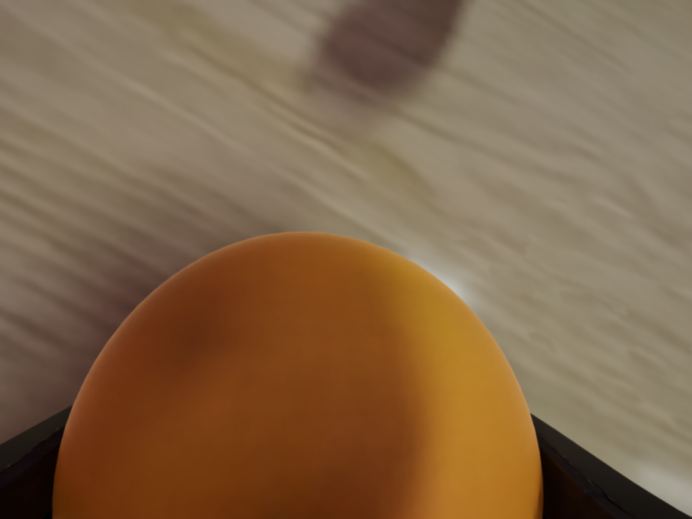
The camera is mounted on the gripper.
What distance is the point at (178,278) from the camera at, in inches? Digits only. 2.8
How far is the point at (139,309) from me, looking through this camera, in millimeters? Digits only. 70
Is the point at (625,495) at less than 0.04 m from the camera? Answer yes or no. no
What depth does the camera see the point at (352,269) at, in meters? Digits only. 0.066
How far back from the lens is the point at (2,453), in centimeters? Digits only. 6.7
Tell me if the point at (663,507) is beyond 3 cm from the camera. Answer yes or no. yes
